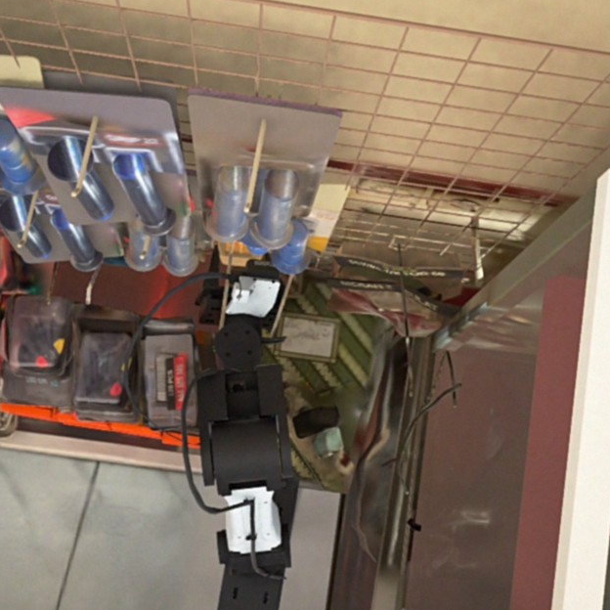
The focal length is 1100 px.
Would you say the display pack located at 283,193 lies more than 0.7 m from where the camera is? yes
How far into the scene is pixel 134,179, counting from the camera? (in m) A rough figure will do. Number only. 1.0
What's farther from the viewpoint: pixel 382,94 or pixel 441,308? pixel 441,308
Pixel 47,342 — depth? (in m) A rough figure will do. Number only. 1.4
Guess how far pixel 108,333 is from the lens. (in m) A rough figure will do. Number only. 1.4
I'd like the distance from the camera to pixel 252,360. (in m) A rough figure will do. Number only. 1.3
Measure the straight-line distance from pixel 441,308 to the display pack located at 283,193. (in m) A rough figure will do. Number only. 0.4
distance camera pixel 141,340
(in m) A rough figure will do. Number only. 1.4
